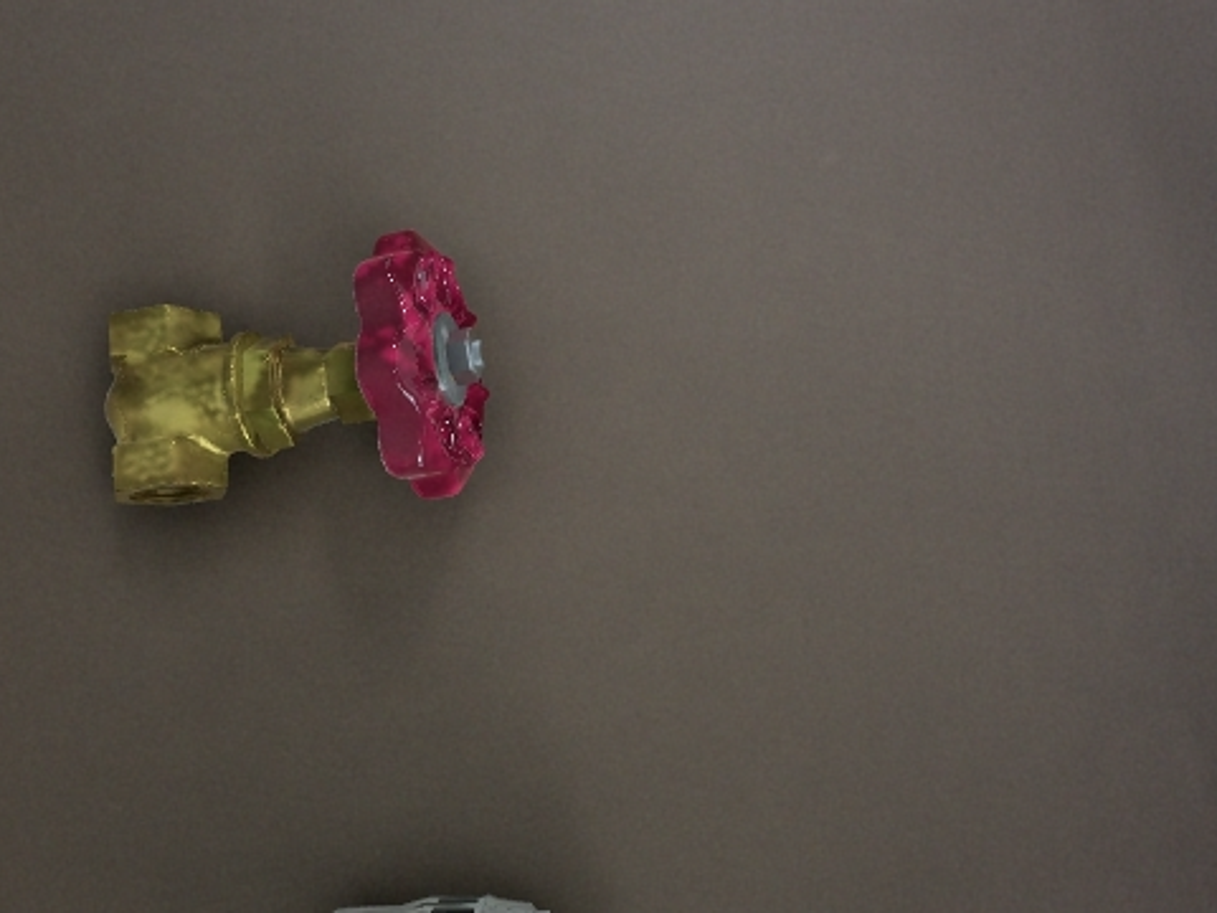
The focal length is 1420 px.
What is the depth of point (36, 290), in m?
0.31
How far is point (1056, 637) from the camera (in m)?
0.30
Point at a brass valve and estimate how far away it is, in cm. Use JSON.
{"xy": [429, 429], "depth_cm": 26.2}
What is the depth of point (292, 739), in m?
0.30
